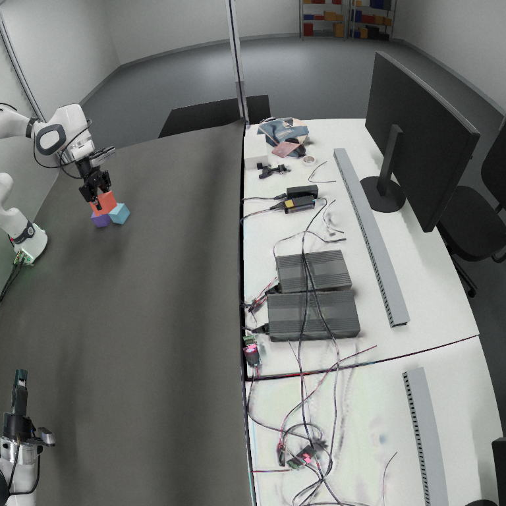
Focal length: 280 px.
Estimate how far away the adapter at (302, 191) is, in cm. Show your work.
Physical size: about 11.4 cm
Opposite edges: (286, 192), (318, 191)
Apparent size = sqrt((318 - 286)^2 + (192 - 191)^2) = 32 px
Distance from the camera = focal length * physical size / apparent size = 280 * 11.4 / 32 = 99.8 cm
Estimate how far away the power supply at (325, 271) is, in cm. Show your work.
Physical size: about 10.8 cm
Opposite edges: (311, 276), (346, 265)
Apparent size = sqrt((346 - 311)^2 + (276 - 265)^2) = 37 px
Distance from the camera = focal length * physical size / apparent size = 280 * 10.8 / 37 = 81.7 cm
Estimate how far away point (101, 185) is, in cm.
74.3
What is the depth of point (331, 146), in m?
1.202
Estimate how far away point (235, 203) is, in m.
0.992
